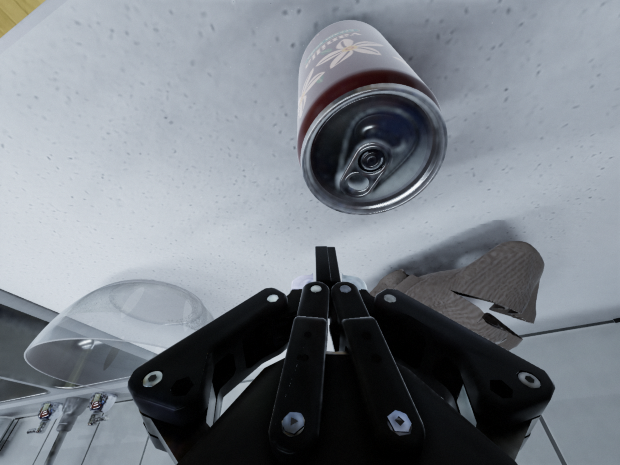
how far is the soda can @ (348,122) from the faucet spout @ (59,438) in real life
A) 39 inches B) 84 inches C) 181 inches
A
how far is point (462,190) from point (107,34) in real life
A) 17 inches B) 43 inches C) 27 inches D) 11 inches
D
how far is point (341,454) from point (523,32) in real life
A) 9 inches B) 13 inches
A
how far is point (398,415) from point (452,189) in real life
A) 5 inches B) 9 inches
B
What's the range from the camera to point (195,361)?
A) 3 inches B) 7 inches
A
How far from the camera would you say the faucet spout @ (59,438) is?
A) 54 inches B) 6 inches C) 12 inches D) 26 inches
D
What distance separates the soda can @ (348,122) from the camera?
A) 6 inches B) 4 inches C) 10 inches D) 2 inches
B
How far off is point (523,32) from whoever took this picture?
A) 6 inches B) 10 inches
A
